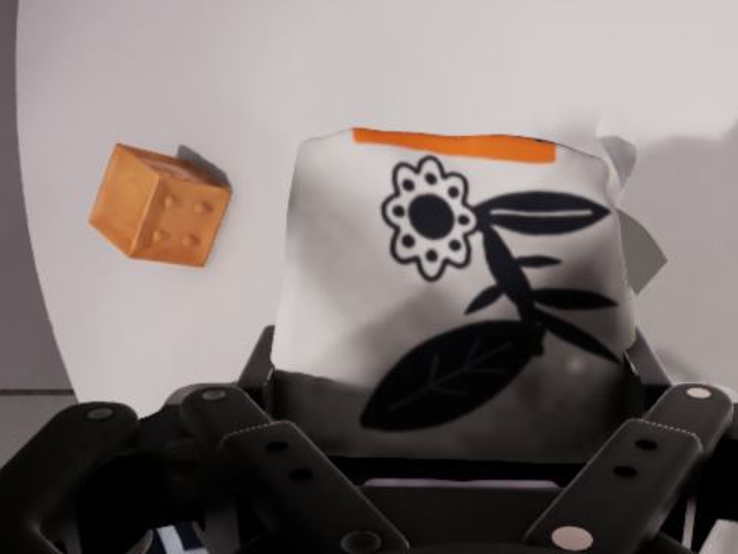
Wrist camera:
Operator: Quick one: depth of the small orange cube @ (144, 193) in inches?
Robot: 20.2
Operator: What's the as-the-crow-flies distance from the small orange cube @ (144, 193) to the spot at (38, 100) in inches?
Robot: 10.3
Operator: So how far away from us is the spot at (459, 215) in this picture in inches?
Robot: 7.3
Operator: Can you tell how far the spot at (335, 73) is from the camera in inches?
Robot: 19.3
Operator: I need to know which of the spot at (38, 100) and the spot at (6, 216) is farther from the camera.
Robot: spot at (6, 216)
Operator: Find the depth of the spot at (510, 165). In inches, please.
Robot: 7.5
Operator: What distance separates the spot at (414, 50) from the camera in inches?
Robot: 17.8
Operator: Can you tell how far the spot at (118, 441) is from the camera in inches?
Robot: 5.6
